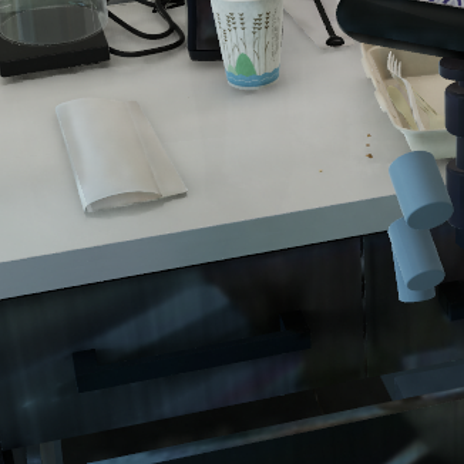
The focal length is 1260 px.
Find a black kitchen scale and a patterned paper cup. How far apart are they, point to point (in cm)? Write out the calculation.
Black kitchen scale: at (41, 57), depth ≈ 145.9 cm
Patterned paper cup: at (261, 17), depth ≈ 135.9 cm
Difference across the image ≈ 25.9 cm
Depth difference = 145.9 − 135.9 = 10.0 cm
Distance = √(difference across the image² + depth difference²) = √(25.9² + 10.0²) = 27.8 cm
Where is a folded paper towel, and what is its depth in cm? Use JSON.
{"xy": [107, 145], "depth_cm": 126.9}
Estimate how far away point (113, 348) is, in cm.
120.0
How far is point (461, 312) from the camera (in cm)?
123.3
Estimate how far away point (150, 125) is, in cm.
133.3
